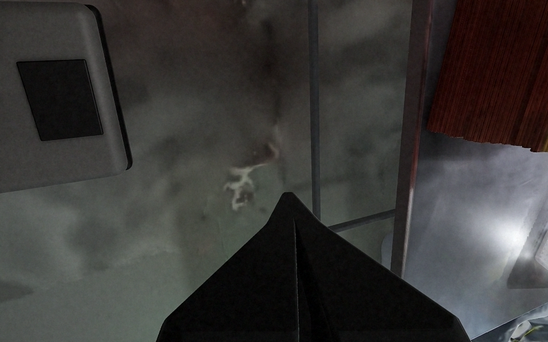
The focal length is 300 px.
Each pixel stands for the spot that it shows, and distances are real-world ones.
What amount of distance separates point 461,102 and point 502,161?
26.9 centimetres

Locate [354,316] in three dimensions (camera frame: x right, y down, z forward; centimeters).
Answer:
(1.1, 2.1, 4.3)

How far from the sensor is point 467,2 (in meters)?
0.466

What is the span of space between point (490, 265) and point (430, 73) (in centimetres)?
54.5

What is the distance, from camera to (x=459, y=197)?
2.059ft

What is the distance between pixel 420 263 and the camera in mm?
647

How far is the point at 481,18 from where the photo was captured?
0.447 m

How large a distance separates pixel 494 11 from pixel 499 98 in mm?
124

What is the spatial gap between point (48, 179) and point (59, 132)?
0.140 metres

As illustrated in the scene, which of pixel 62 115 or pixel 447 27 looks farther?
pixel 62 115

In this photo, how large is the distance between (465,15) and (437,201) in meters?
0.337

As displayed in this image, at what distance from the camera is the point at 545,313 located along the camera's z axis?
109.0cm

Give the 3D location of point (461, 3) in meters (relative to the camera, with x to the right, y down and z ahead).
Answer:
(0.295, -0.264, 0.473)

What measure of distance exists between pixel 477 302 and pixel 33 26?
1308mm

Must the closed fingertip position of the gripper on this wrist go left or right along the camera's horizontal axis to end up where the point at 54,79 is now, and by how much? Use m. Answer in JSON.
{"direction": "left", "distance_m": 0.564}

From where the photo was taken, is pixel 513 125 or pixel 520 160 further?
pixel 520 160

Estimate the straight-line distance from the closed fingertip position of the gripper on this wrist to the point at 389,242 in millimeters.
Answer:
1680

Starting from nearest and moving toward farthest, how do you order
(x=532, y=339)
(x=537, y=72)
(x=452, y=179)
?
(x=537, y=72) < (x=452, y=179) < (x=532, y=339)

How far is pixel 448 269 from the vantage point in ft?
2.269

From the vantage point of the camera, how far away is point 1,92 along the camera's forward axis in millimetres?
740

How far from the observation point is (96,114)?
82.0 cm

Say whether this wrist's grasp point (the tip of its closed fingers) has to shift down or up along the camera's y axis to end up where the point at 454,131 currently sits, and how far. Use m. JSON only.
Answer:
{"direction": "up", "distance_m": 0.077}

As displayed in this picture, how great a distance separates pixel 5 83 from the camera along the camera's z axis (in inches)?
29.02

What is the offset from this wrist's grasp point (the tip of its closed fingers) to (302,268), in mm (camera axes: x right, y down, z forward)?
(1, 8, -50)

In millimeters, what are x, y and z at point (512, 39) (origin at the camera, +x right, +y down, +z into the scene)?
(324, -179, 408)

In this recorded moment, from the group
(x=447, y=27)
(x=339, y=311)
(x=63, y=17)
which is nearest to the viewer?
(x=339, y=311)

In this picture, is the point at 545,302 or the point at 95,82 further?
the point at 545,302
